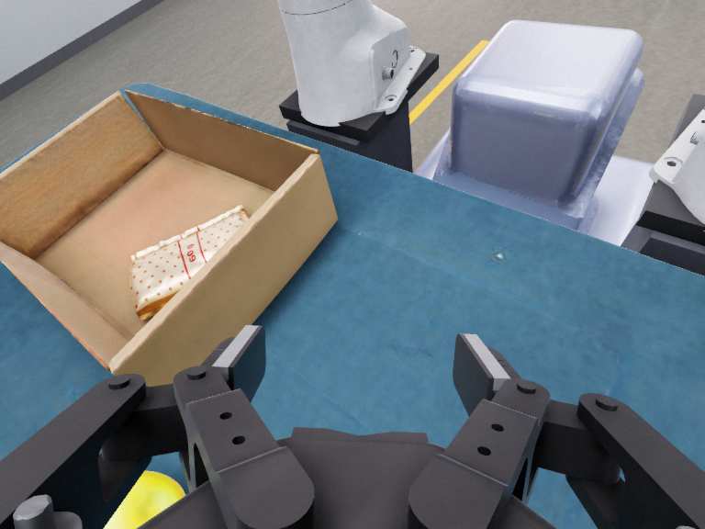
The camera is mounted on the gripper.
Compute the x-y correction (gripper frame, no approach) needed to point the gripper at the surface at (443, 243). Measure in millimeters. Answer: 90 mm to the right, 3 mm up.
Find the left/right offset of the surface at (584, 294) relative to the tips of the gripper. Measure in millimeters. Answer: 207 mm to the right.
How much left-right adjustment before the fingers are lined up with the surface at (95, 287) (millimeters)? Answer: 327 mm to the left.
